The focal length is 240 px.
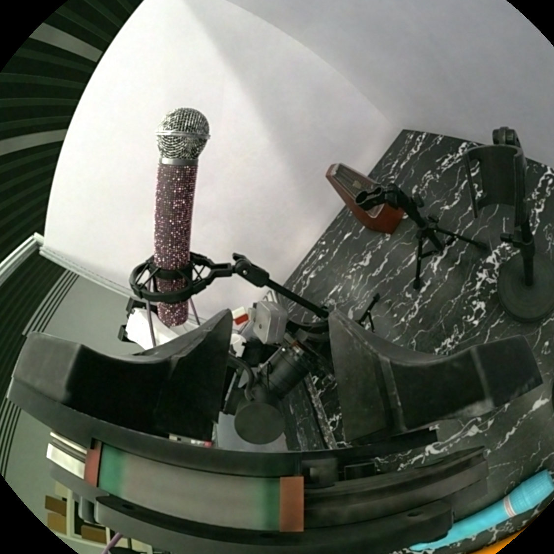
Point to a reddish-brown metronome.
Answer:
(390, 215)

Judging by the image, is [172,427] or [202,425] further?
[202,425]

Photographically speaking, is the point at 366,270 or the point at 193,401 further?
the point at 366,270

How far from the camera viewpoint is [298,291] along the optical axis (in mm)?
757

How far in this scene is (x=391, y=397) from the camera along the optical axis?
0.06m

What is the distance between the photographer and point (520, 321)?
21.7 centimetres

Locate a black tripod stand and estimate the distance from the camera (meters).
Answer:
(387,195), 0.286 meters

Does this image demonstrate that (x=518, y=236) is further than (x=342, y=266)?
No

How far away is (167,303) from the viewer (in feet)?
0.80

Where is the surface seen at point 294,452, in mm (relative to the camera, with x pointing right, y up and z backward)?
(2, -22, -24)

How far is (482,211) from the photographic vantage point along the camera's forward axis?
0.33 m

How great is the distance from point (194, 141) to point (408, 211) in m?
0.30

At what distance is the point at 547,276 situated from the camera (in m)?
0.19

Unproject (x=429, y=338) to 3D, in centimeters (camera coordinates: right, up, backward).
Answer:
(26.6, -10.9, -35.3)

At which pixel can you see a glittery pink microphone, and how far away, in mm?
[181, 163], 180 mm

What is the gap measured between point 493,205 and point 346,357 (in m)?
0.46

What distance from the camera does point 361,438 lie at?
0.09 meters

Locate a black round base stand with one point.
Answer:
[527,270]

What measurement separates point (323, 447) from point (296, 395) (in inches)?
6.60

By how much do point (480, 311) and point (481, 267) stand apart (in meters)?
0.08

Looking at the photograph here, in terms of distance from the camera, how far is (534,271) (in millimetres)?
207
